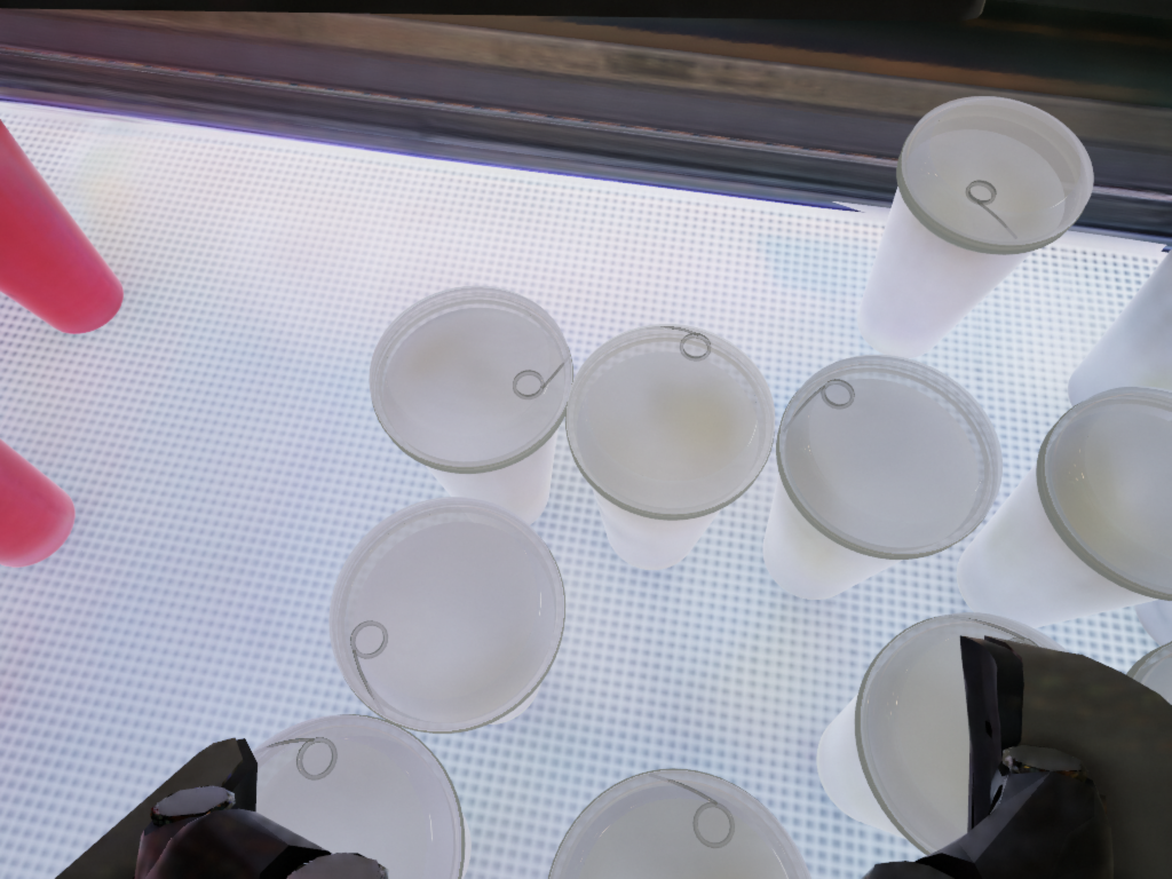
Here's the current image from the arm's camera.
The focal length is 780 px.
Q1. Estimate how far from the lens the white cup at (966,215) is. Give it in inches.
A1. 14.8 in.

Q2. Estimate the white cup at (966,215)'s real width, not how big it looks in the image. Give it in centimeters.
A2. 8.7 cm.

